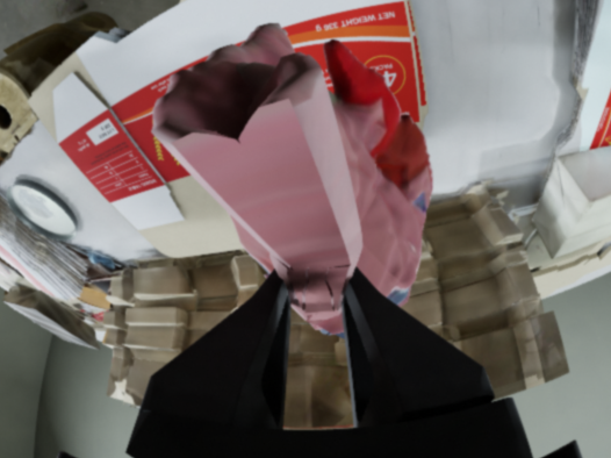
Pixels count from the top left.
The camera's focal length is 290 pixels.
Question: In this picture, how far from the camera is the carton at 601,122?
Answer: 192 millimeters

Question: the camera and the white folded cardboard box at 583,213 more than 490 millimeters apart?
Answer: No

Question: Please identify which of the pink cloth at 265,136 and point 4,231 is nearest the camera.
Answer: The pink cloth at 265,136

Question: What's the range from the camera to point 179,283?
Answer: 370 millimeters

